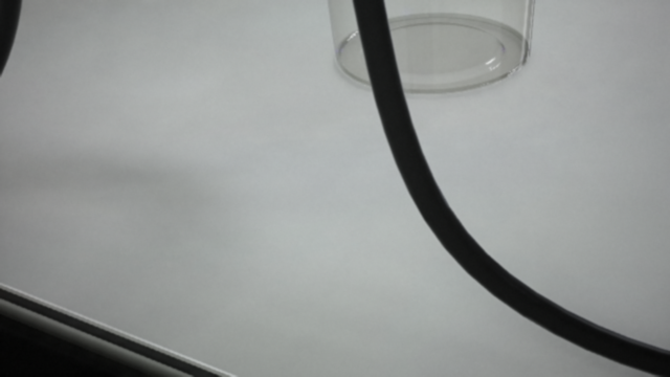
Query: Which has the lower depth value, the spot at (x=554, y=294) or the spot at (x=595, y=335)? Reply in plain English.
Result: The closer one is the spot at (x=595, y=335).
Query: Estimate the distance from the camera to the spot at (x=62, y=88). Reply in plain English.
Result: Around 0.556 metres.
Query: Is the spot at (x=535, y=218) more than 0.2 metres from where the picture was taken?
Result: Yes.
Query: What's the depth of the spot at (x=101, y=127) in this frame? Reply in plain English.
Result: Estimated at 0.526 metres.
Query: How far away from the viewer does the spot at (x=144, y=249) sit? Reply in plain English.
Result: It's roughly 0.451 metres from the lens.
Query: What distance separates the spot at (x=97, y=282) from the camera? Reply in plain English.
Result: Roughly 0.436 metres.
